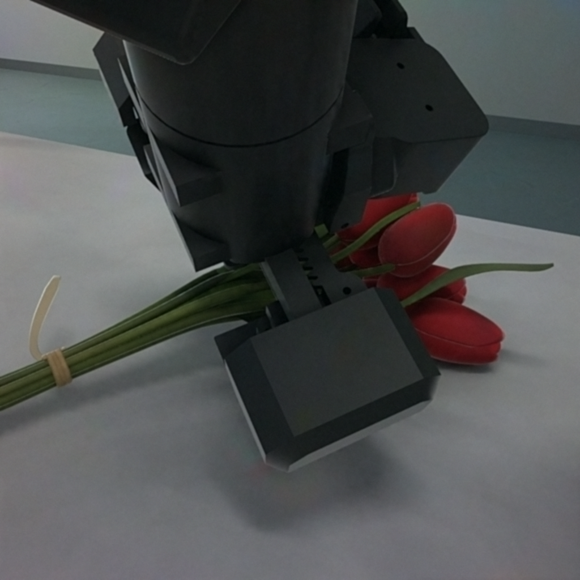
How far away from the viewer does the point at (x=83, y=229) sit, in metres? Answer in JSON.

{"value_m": 0.452}

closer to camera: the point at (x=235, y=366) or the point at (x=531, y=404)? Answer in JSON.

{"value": "point at (x=235, y=366)"}

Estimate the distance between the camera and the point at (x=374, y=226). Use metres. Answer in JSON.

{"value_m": 0.300}

